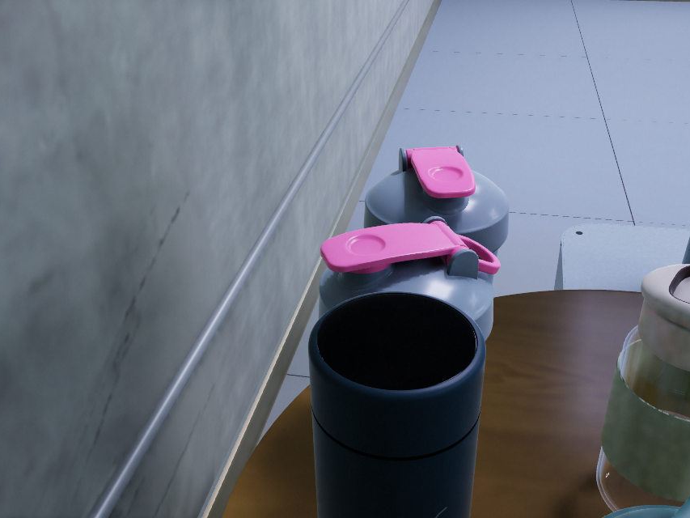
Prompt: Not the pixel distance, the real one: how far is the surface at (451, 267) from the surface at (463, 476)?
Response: 12.2 centimetres.

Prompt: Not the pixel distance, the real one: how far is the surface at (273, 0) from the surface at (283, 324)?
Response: 62.7 centimetres.

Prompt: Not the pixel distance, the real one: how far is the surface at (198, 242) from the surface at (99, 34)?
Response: 36.1 centimetres.

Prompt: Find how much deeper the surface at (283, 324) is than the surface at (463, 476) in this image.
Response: 124.5 centimetres.

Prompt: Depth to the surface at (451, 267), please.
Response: 37.7 centimetres.

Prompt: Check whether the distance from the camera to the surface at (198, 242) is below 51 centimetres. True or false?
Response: False.

